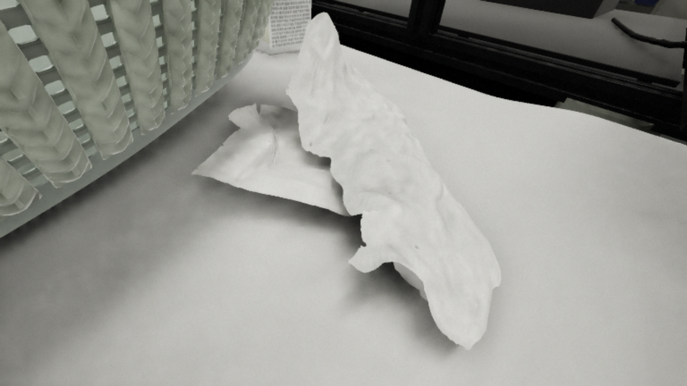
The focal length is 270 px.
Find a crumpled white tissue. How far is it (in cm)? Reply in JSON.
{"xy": [365, 123], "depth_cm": 9.0}
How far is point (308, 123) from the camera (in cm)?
8.5
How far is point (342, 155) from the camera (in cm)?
8.5
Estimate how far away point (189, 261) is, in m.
0.07
